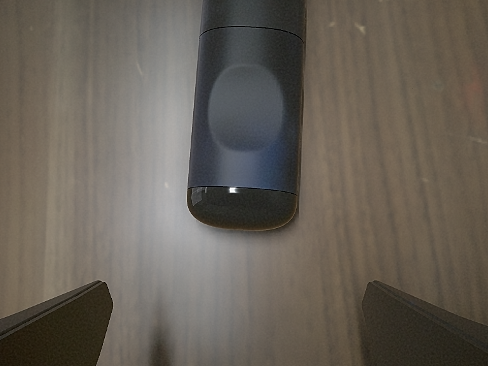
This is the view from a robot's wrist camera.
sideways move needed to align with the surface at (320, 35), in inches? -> Right: 1.4 in
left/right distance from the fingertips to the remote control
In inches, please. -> Right: 0.4 in
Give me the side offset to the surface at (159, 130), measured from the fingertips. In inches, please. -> Left: 1.3 in
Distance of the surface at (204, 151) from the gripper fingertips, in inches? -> ~2.1 in
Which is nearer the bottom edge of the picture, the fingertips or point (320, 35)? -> The fingertips
